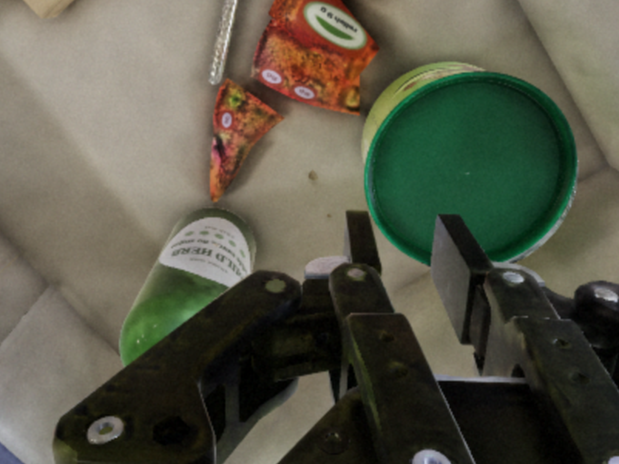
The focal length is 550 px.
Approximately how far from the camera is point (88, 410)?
0.09 meters

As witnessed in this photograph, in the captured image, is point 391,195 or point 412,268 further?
point 412,268

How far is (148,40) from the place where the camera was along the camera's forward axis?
10.59 inches

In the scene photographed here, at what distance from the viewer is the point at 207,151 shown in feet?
0.97

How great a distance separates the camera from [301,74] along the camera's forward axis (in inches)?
10.61

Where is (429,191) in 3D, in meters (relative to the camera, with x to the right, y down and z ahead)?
(0.051, -0.019, 0.235)

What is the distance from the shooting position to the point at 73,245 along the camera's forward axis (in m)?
0.32

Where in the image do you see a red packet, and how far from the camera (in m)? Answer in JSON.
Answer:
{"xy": [311, 73], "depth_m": 0.269}

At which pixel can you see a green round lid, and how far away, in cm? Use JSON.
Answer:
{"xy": [414, 170], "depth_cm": 23.1}

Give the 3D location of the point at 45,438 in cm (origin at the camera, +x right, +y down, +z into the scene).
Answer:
(-12.7, 9.7, 27.8)

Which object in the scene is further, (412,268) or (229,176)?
(412,268)

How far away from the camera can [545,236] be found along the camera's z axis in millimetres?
247

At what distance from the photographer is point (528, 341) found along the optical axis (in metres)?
0.10

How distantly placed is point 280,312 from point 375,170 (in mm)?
126

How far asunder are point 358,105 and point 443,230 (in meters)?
0.14

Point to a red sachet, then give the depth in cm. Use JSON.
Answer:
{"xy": [244, 124], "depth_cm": 28.1}

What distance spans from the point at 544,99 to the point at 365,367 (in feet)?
0.54

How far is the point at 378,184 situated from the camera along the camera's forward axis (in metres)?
0.23

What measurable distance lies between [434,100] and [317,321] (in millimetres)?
129
